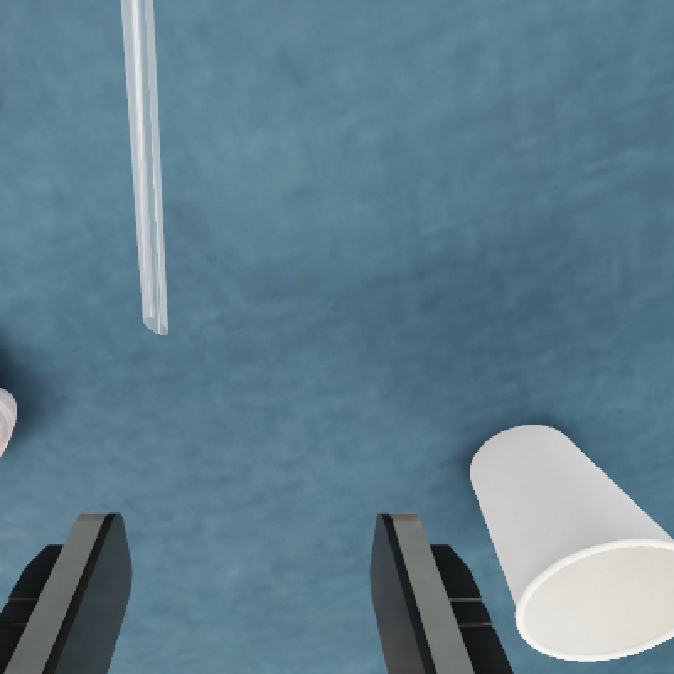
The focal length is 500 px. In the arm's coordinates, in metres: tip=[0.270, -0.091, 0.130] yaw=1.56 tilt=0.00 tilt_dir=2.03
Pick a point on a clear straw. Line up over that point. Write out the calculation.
Clear straw: at (142, 88)
Spot straight below the gripper: (262, 284)
Gap right in the image ≈ -0.042 m
Gap up in the image ≈ 0.078 m
Image right, in the arm's axes = (cos(yaw), sin(yaw)) = (cos(1.56), sin(1.56)) = (0.011, 1.000)
Image up, in the arm's axes = (-sin(yaw), cos(yaw)) = (-1.000, 0.011)
Move = gap right * image right + gap up * image up = -0.042 * (0.011, 1.000) + 0.078 * (-1.000, 0.011) = (-0.078, -0.041) m
Target = tip + move = (0.270, -0.091) + (-0.078, -0.041) = (0.192, -0.132) m
Length of the move = sqrt((-0.078)^2 + (-0.041)^2) = 0.088 m
Lined up before moving (within 0.02 m)? 0.088 >= 0.02, so no
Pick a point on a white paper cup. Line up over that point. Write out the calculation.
White paper cup: at (570, 590)
Spot straight below the gripper: (262, 284)
Gap right in the image ≈ 0.146 m
Gap up in the image ≈ -0.136 m
Image right, in the arm's axes = (cos(yaw), sin(yaw)) = (cos(1.56), sin(1.56)) = (0.011, 1.000)
Image up, in the arm's axes = (-sin(yaw), cos(yaw)) = (-1.000, 0.011)
Move = gap right * image right + gap up * image up = 0.146 * (0.011, 1.000) + (-0.136) * (-1.000, 0.011) = (0.138, 0.145) m
Target = tip + move = (0.270, -0.091) + (0.138, 0.145) = (0.408, 0.054) m
Length of the move = sqrt(0.138^2 + 0.145^2) = 0.200 m
Lined up before moving (within 0.02 m)? 0.200 >= 0.02, so no
